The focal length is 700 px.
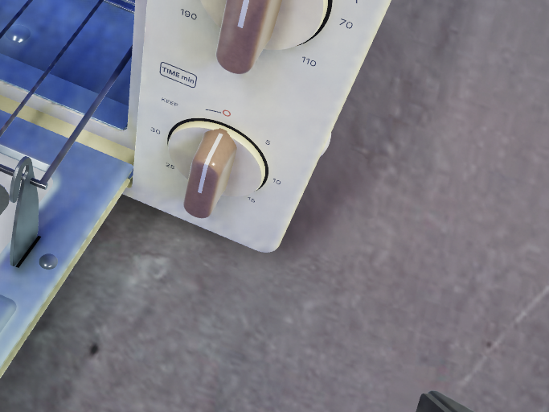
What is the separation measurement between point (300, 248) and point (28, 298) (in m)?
0.135

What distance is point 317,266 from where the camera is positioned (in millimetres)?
322

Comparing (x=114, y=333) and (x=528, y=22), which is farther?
(x=528, y=22)

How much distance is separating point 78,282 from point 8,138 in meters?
0.066

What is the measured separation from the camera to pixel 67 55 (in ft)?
1.026

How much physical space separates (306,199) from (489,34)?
0.181 meters

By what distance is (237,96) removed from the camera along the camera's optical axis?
220 millimetres

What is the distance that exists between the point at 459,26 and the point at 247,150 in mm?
252

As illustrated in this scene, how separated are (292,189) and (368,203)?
108 millimetres

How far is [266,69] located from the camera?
0.207 m

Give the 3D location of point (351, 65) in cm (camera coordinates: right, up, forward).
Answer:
(2.1, 3.9, 19.6)

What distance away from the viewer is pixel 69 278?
0.292 m

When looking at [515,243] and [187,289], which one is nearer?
[187,289]

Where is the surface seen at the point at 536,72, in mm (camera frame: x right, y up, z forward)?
(155, 79, 427)

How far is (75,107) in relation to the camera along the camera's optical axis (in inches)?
11.30

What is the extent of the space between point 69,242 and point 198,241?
78 mm

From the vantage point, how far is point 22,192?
0.222 m

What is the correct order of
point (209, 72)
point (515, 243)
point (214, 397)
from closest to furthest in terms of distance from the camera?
point (209, 72)
point (214, 397)
point (515, 243)

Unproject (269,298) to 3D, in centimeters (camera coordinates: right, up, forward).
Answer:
(-0.2, -4.1, 30.8)

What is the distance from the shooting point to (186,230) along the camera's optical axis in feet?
1.041

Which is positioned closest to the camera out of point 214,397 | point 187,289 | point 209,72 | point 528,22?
point 209,72

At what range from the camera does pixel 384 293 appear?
12.69 inches

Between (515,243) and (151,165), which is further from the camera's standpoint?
(515,243)
